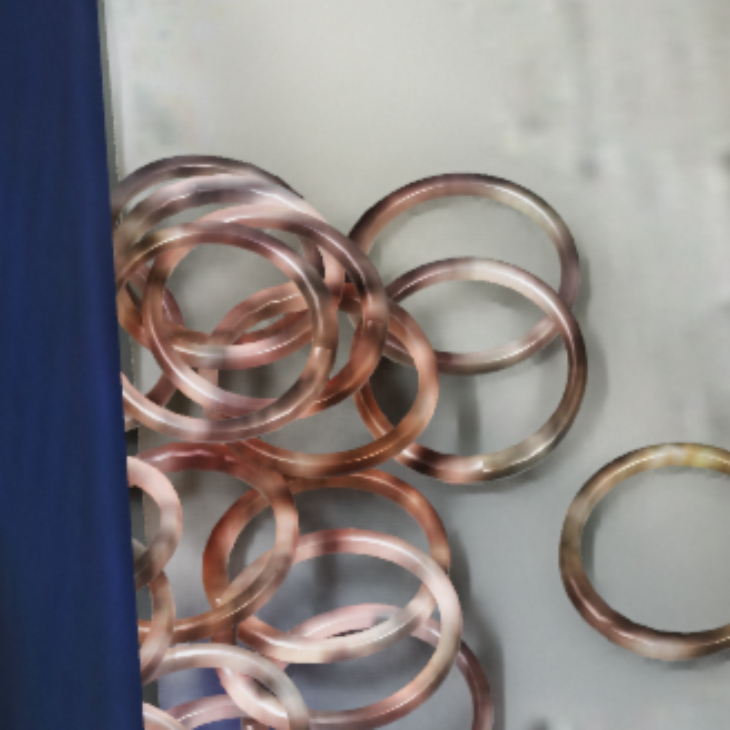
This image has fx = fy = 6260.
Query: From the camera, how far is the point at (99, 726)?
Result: around 36.3 cm
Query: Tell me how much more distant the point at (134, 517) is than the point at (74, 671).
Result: around 16.4 cm
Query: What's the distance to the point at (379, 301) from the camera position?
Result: around 52.6 cm
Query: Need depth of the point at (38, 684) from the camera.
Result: around 35.7 cm
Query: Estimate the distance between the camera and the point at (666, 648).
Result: around 51.7 cm
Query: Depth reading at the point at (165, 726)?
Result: around 50.1 cm
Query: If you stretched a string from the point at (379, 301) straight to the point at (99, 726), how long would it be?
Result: around 16.6 cm
